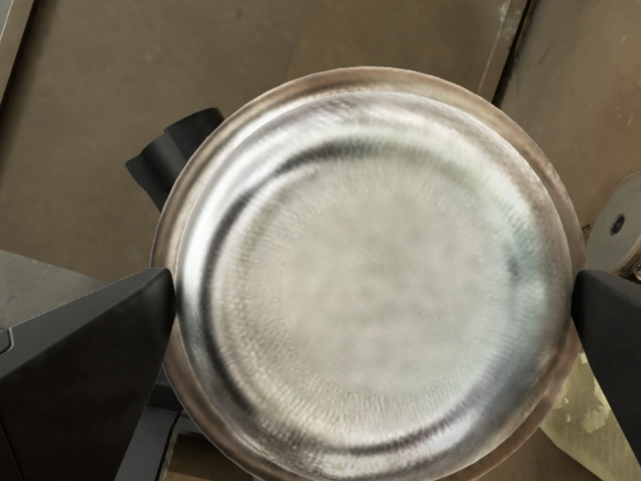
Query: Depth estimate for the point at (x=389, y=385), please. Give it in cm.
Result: 10.4 cm
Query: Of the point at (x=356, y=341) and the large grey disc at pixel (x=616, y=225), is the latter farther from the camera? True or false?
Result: True
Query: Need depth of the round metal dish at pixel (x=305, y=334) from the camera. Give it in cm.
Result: 10.4 cm
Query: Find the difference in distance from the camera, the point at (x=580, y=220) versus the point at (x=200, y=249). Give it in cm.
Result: 58.0 cm
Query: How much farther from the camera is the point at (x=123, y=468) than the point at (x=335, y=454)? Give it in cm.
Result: 23.4 cm
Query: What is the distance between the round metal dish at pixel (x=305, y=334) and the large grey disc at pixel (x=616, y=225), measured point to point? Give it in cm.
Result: 58.4 cm
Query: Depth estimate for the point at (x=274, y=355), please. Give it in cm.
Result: 10.4 cm
